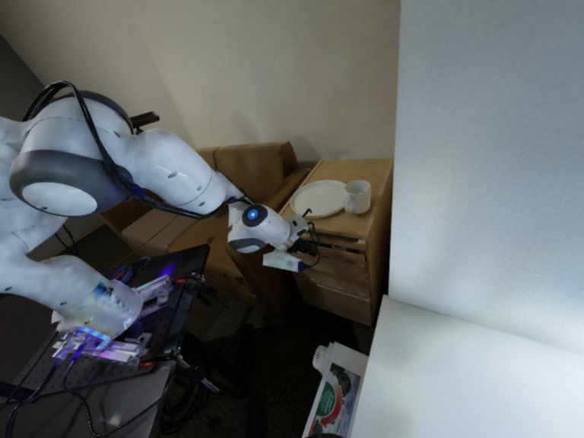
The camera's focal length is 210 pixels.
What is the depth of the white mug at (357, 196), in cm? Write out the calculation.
Physical size ≈ 12.5 cm
Edge pixels: (357, 180), (357, 213)
Size in the image = 213 - 180 = 33 px
Depth = focal length * physical size / size in the image = 210 * 12.5 / 33 = 79.5 cm
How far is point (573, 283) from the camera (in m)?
0.275
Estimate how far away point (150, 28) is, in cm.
140.4
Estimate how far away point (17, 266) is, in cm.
41.1
